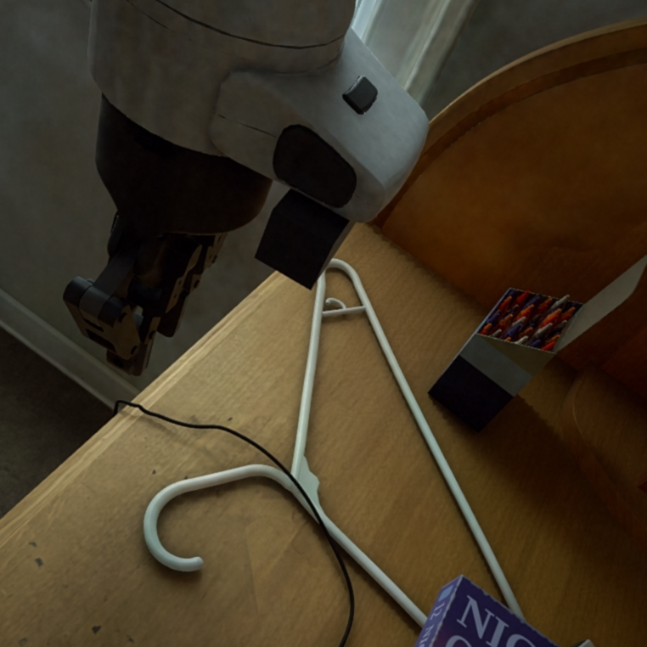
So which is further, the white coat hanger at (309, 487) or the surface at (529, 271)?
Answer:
surface at (529, 271)
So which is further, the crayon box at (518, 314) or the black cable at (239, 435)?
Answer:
crayon box
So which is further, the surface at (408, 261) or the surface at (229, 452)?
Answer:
surface at (408, 261)
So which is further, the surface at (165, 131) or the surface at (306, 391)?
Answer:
surface at (306, 391)
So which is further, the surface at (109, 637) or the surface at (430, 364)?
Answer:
surface at (430, 364)
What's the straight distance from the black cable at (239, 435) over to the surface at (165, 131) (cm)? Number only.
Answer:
25.9
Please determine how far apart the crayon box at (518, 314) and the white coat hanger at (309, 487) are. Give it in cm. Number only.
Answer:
21.7
